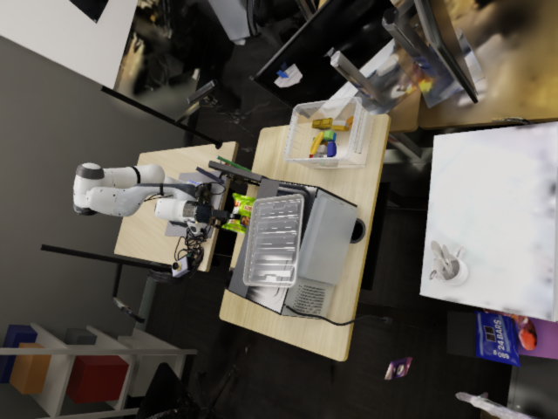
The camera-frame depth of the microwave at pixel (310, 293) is 1.42 metres.
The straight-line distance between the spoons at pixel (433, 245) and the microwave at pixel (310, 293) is 0.49 metres.
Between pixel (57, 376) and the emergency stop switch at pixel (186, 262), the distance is 1.26 metres.
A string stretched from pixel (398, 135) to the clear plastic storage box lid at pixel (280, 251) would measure 1.12 metres.
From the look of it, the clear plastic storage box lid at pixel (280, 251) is 1.38 metres from the camera.
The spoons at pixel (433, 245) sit 1.07 metres from the camera.
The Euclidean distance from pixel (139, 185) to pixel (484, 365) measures 1.74 metres.
